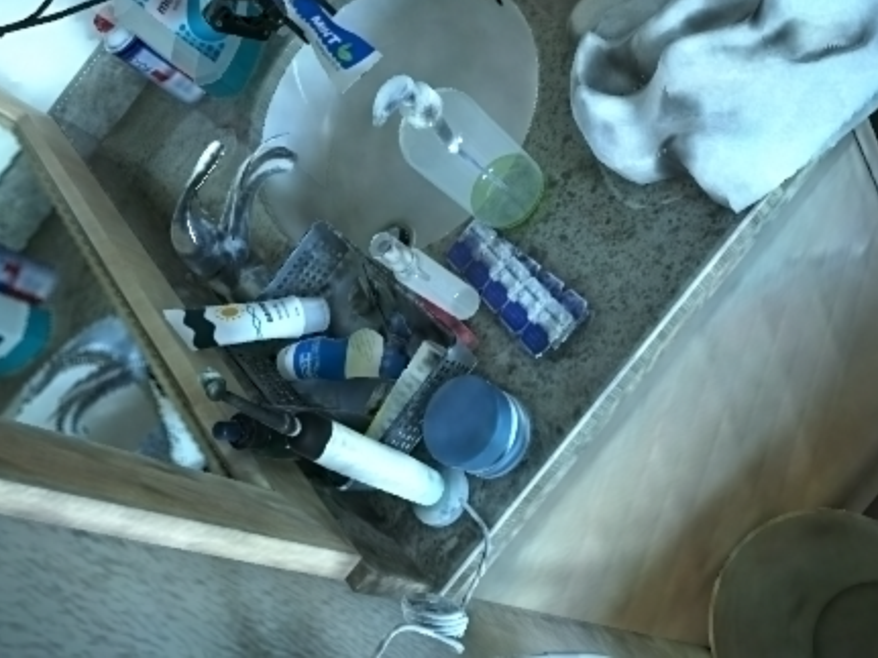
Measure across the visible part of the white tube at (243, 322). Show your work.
Actual span ≈ 13.9 cm
Edge pixels: (177, 330), (329, 313)
Span in the image = √((329 − 177)² + (330 − 313)²) = 153 px
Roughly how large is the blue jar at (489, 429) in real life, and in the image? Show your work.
Actual span ≈ 8.3 cm
Edge pixels: (426, 408), (527, 442)
Span in the image = √((527 − 426)² + (442 − 408)²) = 107 px
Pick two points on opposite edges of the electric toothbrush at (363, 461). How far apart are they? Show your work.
Actual span ≈ 2.9 cm
Edge pixels: (356, 478), (374, 440)
Span in the image = √((374 − 356)² + (478 − 440)²) = 42 px
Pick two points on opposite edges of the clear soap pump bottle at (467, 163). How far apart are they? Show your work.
Actual span ≈ 7.0 cm
Edge pixels: (442, 190), (502, 129)
Span in the image = √((502 − 442)² + (190 − 129)²) = 86 px
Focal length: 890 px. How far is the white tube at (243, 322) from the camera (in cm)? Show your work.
Distance = focal length × actual span / span in the image = 890 × 13.9 / 153 = 80.9 cm
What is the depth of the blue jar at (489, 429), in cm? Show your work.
Distance = focal length × actual span / span in the image = 890 × 8.3 / 107 = 69.0 cm
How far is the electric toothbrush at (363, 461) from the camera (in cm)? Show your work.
Distance = focal length × actual span / span in the image = 890 × 2.9 / 42 = 61.5 cm
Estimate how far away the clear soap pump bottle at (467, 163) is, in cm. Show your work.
Distance = focal length × actual span / span in the image = 890 × 7.0 / 86 = 72.4 cm
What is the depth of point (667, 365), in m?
0.774
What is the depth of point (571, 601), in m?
0.907
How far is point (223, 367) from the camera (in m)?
0.786
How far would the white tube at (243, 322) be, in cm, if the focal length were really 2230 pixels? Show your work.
Distance = focal length × actual span / span in the image = 2230 × 13.9 / 153 = 202.6 cm
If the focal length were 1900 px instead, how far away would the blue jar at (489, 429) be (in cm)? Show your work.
Distance = focal length × actual span / span in the image = 1900 × 8.3 / 107 = 147.4 cm
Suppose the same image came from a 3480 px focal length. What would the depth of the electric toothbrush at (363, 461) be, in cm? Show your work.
Distance = focal length × actual span / span in the image = 3480 × 2.9 / 42 = 240.3 cm
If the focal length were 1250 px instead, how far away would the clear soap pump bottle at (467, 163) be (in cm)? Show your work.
Distance = focal length × actual span / span in the image = 1250 × 7.0 / 86 = 101.7 cm
